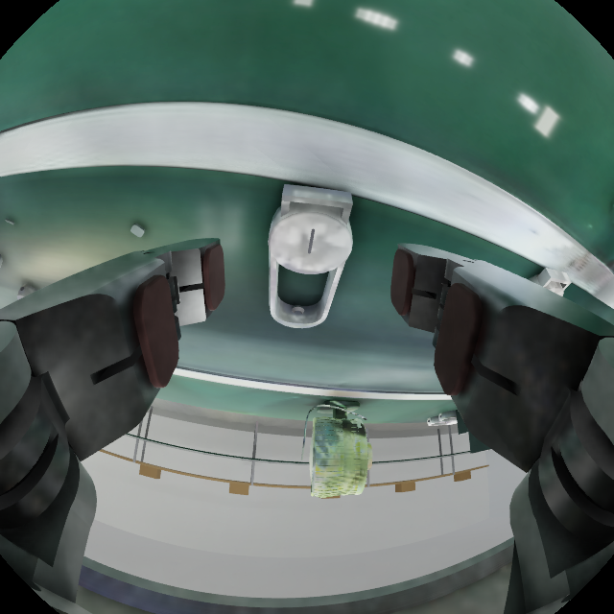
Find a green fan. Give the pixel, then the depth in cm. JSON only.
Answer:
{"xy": [351, 456], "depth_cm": 46.1}

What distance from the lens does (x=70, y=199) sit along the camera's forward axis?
6.59 inches

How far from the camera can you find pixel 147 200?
181mm

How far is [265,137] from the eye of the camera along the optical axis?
5.63 inches

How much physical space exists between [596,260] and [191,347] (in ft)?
1.914

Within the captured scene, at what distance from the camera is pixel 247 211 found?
195mm

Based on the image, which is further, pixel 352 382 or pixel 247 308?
pixel 352 382

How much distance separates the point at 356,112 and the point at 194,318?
0.467 feet

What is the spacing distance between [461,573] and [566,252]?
0.587 metres

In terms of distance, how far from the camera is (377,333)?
340mm

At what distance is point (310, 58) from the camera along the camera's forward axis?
0.333 feet

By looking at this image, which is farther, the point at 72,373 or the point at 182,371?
the point at 182,371

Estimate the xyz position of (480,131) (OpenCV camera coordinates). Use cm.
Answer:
(11.1, -11.2, 12.4)

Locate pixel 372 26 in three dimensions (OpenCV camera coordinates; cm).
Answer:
(3.4, -14.4, 8.3)

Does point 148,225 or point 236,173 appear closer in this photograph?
point 236,173

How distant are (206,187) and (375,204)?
0.408ft

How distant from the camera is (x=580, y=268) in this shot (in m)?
0.205

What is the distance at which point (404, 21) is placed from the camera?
77 millimetres
